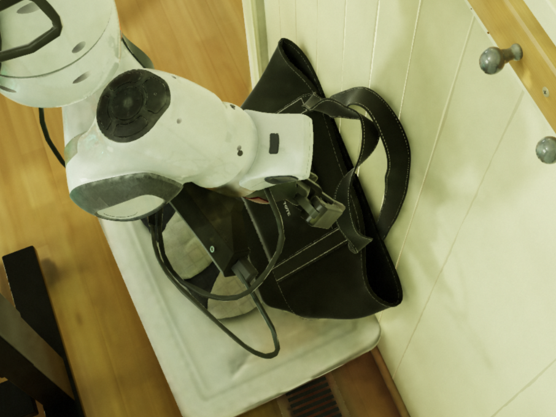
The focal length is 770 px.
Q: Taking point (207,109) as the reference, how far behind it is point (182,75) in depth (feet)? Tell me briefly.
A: With point (207,109) set to zero depth, point (182,75) sits at 4.1 feet.
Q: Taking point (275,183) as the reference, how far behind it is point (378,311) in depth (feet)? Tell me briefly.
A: With point (275,183) set to zero depth, point (378,311) sits at 1.6 feet.
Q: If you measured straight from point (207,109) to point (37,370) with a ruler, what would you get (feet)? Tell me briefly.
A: The real-world distance between point (207,109) and point (37,370) is approximately 2.5 feet.
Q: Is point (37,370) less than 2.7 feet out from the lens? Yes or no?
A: no
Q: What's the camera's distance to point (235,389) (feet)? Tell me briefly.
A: From where the picture was taken, point (235,389) is about 4.8 feet away.
